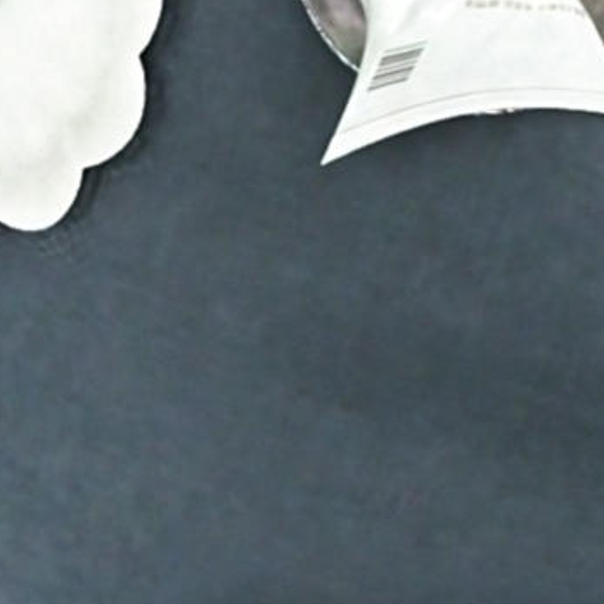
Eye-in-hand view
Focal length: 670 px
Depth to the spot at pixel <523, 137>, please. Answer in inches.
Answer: 9.0 inches
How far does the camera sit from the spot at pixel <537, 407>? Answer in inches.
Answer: 9.7 inches
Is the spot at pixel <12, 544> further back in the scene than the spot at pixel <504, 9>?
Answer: Yes
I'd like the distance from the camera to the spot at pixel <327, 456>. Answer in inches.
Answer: 10.3 inches
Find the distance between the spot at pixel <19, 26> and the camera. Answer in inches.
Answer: 10.0 inches
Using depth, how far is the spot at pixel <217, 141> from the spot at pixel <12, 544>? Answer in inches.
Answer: 8.6 inches
